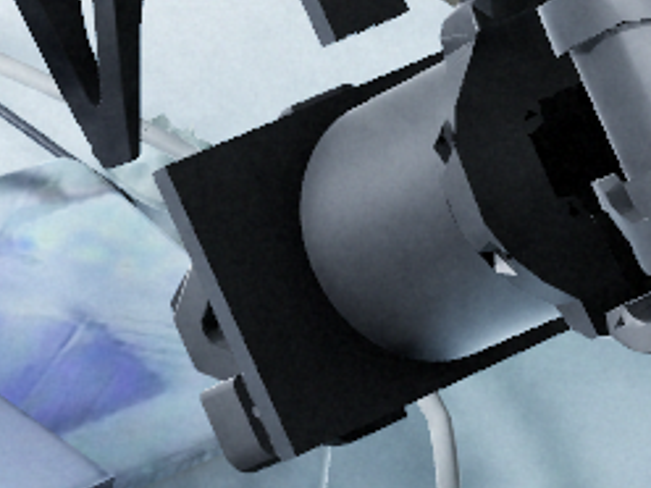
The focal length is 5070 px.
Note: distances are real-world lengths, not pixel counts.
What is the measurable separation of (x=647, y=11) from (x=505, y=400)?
341mm

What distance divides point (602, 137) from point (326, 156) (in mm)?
61

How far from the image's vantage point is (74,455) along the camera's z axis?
986 mm

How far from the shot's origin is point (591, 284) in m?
0.996

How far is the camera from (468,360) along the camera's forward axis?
105.7 cm

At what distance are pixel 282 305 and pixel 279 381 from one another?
1.6 centimetres

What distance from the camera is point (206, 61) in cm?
136.9

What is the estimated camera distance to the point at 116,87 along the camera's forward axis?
118.3cm

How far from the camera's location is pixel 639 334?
98.6 cm

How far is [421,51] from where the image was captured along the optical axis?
4.530 ft

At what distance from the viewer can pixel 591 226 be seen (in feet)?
3.280

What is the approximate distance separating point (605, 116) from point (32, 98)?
41.6 centimetres

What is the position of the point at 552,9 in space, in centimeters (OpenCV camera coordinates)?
(4.2, -4.4, 94.9)

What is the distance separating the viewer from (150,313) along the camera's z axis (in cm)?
121.8

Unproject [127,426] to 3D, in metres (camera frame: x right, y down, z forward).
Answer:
(-0.046, 0.043, 1.182)

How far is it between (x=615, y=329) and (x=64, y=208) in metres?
0.284

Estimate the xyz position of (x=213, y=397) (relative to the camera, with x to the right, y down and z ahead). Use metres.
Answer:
(-0.023, 0.032, 1.049)
